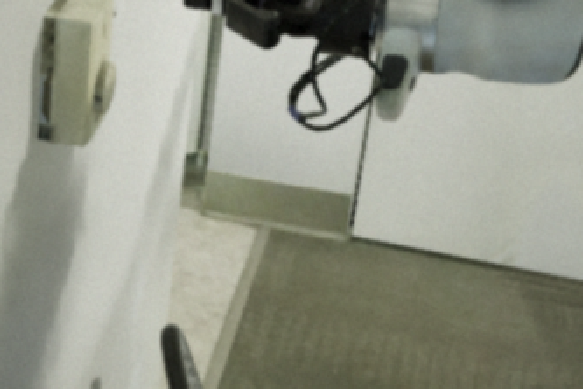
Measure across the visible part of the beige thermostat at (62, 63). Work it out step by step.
Actual span ≈ 4.5 cm
Endpoints: (42, 62), (99, 65)
Span in the image = sqrt((99 - 42)^2 + (65 - 62)^2) = 57 px
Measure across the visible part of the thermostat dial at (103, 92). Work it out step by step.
Actual span ≈ 4.4 cm
Endpoints: (100, 113), (108, 60)
Span in the image = sqrt((108 - 100)^2 + (113 - 60)^2) = 54 px
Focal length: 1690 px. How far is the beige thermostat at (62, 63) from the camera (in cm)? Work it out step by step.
Depth = focal length * actual span / span in the image = 1690 * 4.5 / 57 = 133.4 cm
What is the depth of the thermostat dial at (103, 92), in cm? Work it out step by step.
Depth = focal length * actual span / span in the image = 1690 * 4.4 / 54 = 137.7 cm
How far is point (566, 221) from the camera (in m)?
3.37
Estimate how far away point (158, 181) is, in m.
2.01
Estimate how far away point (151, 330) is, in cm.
218.7
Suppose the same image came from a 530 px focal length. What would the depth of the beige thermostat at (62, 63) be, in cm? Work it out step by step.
Depth = focal length * actual span / span in the image = 530 * 4.5 / 57 = 41.8 cm
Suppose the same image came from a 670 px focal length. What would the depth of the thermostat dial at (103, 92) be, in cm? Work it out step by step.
Depth = focal length * actual span / span in the image = 670 * 4.4 / 54 = 54.6 cm
